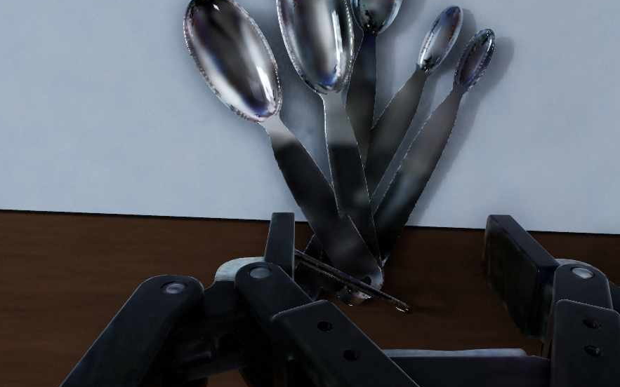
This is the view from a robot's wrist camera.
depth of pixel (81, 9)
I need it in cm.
Close to 18.9 centimeters.
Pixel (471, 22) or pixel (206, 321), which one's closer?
Pixel (206, 321).
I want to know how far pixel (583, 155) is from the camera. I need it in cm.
Its depth is about 19.8 centimeters.
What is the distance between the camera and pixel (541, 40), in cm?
Depth: 19.6 centimeters.
